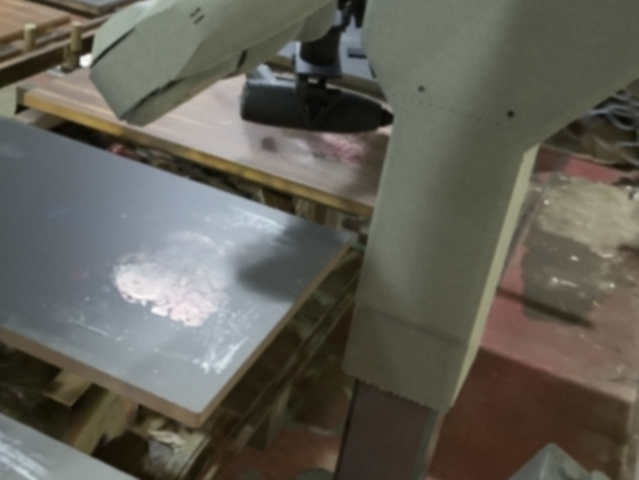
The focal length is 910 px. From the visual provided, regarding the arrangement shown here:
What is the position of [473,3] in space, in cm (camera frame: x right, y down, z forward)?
(16.7, -25.7, 98.8)

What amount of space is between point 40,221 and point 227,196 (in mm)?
260

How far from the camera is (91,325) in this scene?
94.5 cm

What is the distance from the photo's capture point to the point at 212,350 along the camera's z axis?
94.2 cm

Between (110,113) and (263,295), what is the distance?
544mm

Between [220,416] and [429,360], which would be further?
[220,416]

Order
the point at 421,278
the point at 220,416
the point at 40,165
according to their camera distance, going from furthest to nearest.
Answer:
the point at 220,416, the point at 40,165, the point at 421,278

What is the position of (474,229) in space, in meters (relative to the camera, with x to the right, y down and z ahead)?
(0.184, -0.012, 1.097)

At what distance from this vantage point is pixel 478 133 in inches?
41.20

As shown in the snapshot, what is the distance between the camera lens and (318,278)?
1.106m

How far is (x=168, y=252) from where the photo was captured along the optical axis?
3.579 ft

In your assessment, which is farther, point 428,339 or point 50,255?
point 428,339

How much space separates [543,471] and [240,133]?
2.197 ft

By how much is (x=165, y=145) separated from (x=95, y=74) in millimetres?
519

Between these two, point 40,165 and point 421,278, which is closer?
point 421,278

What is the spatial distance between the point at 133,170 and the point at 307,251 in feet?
0.964

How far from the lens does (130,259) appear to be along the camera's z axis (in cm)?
106.5

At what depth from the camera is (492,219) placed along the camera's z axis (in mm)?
1083

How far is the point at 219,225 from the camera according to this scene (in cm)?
116.6

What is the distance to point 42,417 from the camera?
1.443m

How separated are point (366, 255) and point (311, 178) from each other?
0.710 ft

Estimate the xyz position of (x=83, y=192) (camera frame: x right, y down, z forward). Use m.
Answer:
(-0.313, -0.063, 1.185)

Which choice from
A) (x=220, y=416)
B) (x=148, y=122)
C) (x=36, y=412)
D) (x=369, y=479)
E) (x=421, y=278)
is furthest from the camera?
(x=220, y=416)
